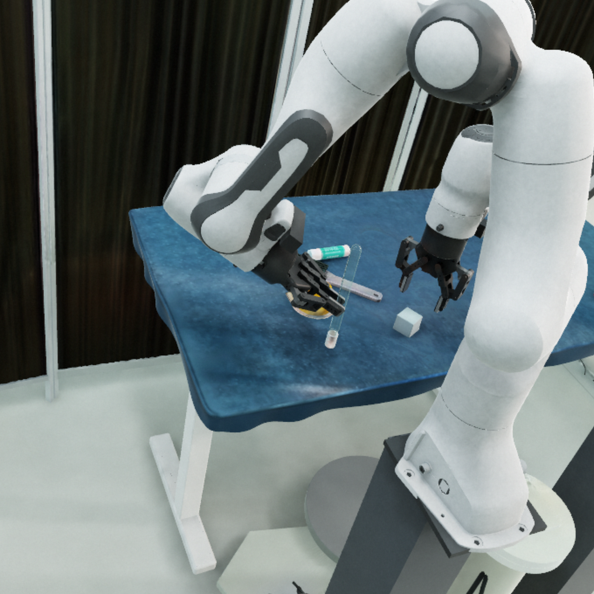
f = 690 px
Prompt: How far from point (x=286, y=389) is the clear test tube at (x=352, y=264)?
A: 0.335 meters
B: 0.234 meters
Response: B

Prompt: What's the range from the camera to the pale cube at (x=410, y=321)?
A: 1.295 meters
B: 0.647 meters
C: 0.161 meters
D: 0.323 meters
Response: A

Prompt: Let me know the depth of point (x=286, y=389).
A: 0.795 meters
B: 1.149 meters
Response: B

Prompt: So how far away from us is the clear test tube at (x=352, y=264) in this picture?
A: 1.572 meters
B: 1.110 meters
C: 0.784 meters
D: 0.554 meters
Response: B

